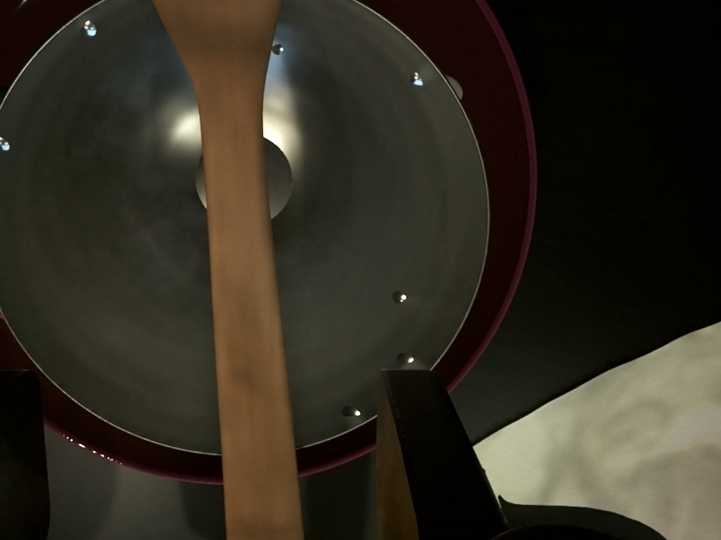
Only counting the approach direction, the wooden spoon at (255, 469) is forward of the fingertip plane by 9.8 centimetres.
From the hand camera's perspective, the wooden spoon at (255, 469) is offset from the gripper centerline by 5.1 centimetres down.
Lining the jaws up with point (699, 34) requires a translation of 12.9 centimetres to the right and 6.4 centimetres up.
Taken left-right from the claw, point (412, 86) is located 3.6 centimetres to the right.
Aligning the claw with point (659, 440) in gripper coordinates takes 13.3 centimetres to the right and 7.3 centimetres down.
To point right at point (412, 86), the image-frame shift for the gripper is up.
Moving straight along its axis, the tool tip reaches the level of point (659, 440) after 16.6 centimetres.
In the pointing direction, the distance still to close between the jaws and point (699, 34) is 16.0 centimetres.
